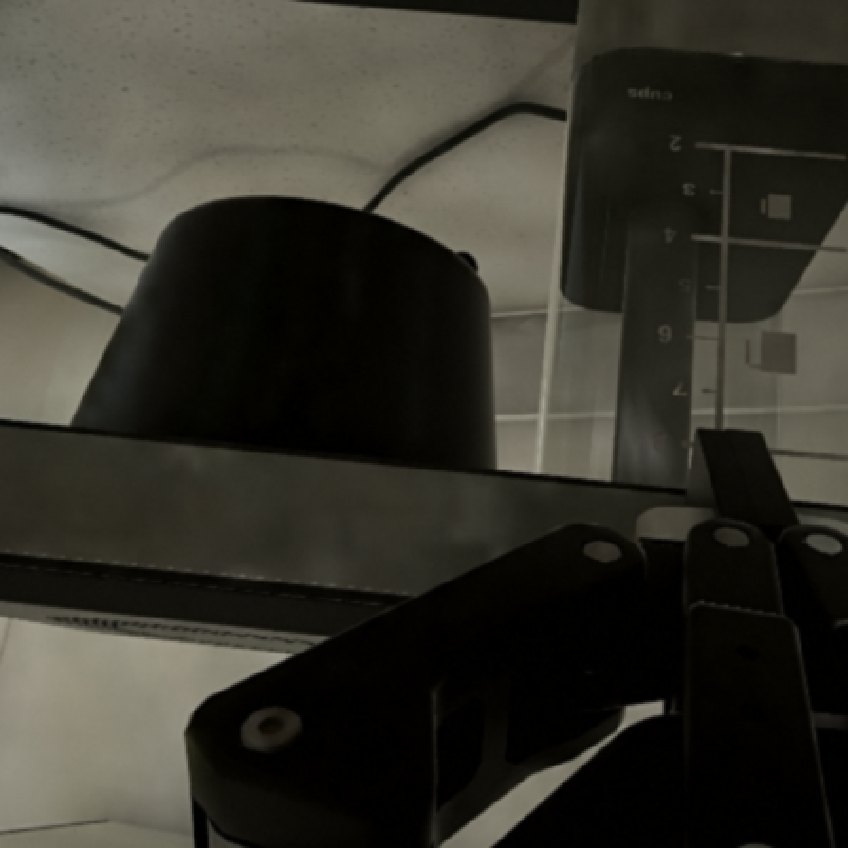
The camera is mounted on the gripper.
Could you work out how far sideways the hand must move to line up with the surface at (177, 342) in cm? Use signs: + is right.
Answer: -12.9
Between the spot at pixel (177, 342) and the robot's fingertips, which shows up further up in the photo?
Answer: the spot at pixel (177, 342)
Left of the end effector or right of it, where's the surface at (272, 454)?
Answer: left
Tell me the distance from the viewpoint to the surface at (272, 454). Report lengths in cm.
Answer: 19.7
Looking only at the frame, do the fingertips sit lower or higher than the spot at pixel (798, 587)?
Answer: higher
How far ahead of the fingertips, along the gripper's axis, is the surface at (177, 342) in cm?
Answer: 6.8
